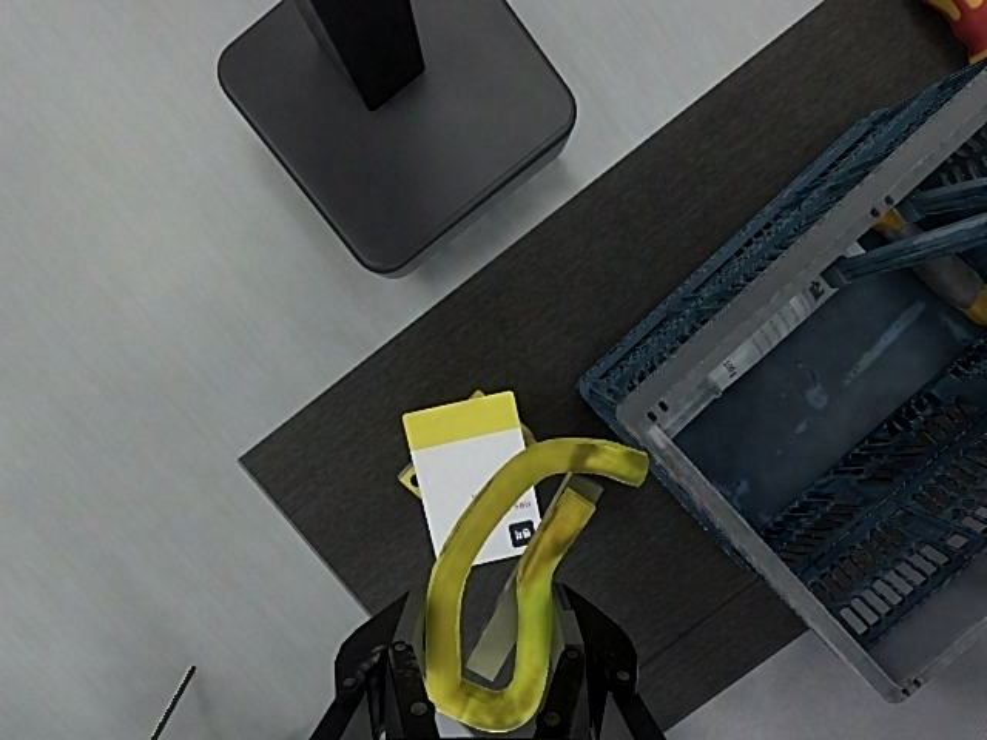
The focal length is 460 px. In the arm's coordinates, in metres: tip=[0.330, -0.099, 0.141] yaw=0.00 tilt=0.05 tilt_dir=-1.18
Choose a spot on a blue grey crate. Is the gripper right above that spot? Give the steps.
Blue grey crate: at (771, 429)
Going straight down, the gripper lands at: (487, 505)
Gap right in the image ≈ 0.224 m
Gap up in the image ≈ 0.034 m
Image right, in the arm's axes = (cos(yaw), sin(yaw)) = (cos(0.00), sin(0.00)) = (1.000, 0.000)
Image up, in the arm's axes = (-sin(yaw), cos(yaw)) = (0.000, 1.000)
Move = gap right * image right + gap up * image up = 0.224 * (1.000, 0.000) + 0.034 * (0.000, 1.000) = (0.224, 0.034) m
New position = tip + move = (0.330, -0.099) + (0.224, 0.034) = (0.554, -0.065) m
Length of the move = sqrt(0.224^2 + 0.034^2) = 0.227 m
Lined up (within 0.02 m)? 0.227 >= 0.02, so no
